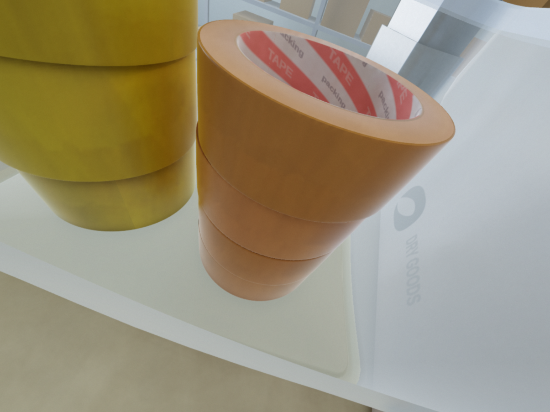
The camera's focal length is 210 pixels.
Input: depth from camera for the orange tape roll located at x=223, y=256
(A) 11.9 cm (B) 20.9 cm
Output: (A) 11.9 cm
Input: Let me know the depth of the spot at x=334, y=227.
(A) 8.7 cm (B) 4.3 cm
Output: (A) 8.7 cm
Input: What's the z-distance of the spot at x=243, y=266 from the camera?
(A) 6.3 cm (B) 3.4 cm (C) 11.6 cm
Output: (C) 11.6 cm
